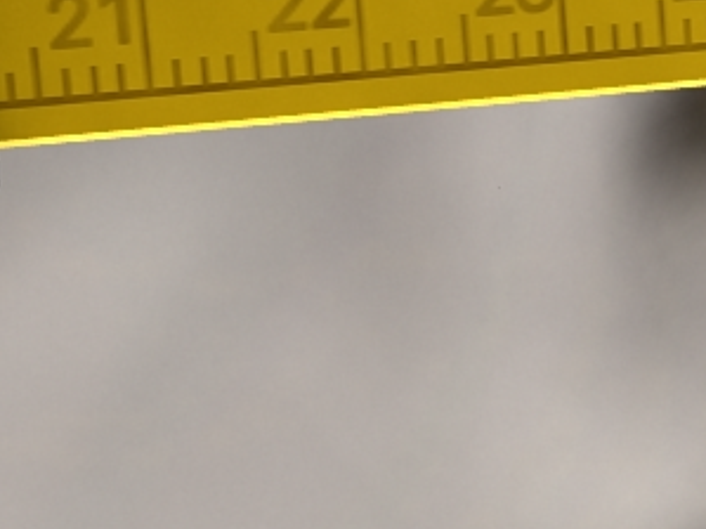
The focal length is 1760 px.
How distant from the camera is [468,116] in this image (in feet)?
1.276

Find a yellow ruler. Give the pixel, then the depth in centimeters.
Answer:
[357,15], 21.4 centimeters

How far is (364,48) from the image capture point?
215 millimetres

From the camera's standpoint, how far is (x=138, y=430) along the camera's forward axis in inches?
15.37

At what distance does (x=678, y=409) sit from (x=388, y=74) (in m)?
0.214

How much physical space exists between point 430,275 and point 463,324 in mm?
14

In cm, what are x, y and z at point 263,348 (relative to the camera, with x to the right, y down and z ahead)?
(-2.0, 1.8, 39.3)

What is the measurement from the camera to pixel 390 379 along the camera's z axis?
0.398 m

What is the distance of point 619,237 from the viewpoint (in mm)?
402

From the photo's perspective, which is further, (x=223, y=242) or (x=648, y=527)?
(x=648, y=527)

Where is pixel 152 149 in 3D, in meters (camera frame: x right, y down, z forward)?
(-0.043, -0.025, 0.382)

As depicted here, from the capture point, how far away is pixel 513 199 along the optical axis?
39.4 centimetres

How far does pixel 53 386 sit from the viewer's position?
385mm

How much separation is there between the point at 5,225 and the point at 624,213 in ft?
0.451

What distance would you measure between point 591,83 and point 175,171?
17.9 centimetres

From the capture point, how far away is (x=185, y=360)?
39.1cm
